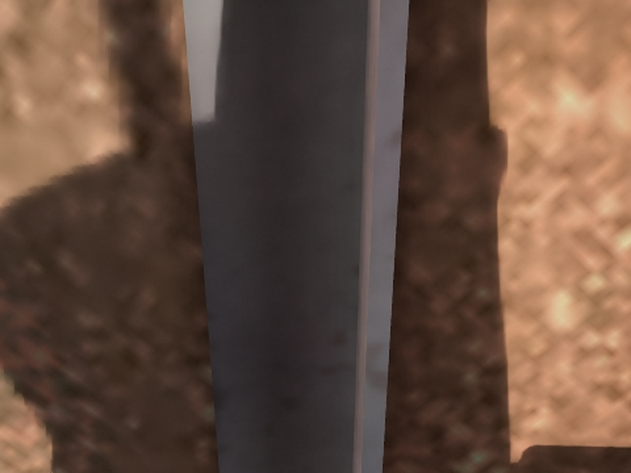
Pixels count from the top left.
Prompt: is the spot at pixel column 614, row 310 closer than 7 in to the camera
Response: Yes.

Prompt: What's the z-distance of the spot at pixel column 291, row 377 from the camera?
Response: Approximately 3.6 in.

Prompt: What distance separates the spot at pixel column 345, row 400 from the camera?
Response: Approximately 3.7 in.

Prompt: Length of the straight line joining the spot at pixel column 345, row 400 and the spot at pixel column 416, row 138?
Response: Approximately 1.6 in.

